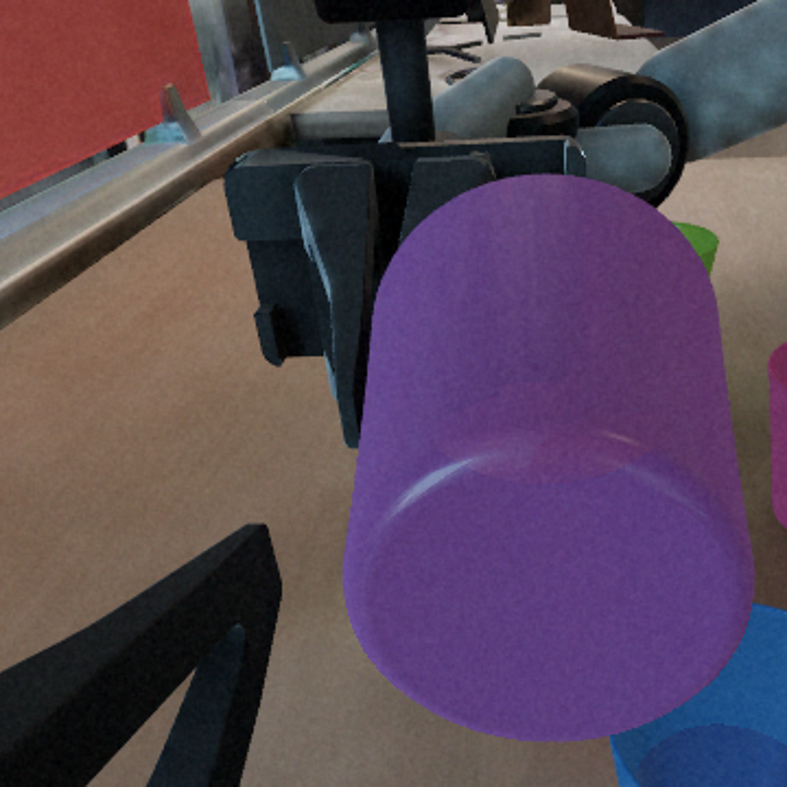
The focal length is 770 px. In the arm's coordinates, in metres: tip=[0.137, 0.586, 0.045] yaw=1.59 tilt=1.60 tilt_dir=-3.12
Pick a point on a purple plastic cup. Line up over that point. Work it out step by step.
Purple plastic cup: at (551, 315)
Spot straight below the gripper: (549, 682)
Gap right in the image ≈ 0.002 m
Gap up in the image ≈ 0.015 m
Image right, in the arm's axes = (cos(yaw), sin(yaw)) = (cos(1.59), sin(1.59)) = (-0.019, 1.000)
Image up, in the arm's axes = (-sin(yaw), cos(yaw)) = (-1.000, -0.019)
Move = gap right * image right + gap up * image up = 0.002 * (-0.019, 1.000) + 0.015 * (-1.000, -0.019) = (-0.015, 0.002) m
Goal = tip + move = (0.137, 0.586) + (-0.015, 0.002) = (0.122, 0.588) m
Distance to move = sqrt((-0.015)^2 + 0.002^2) = 0.015 m
Lined up before the move (within 0.02 m)? 0.015 < 0.02, so yes
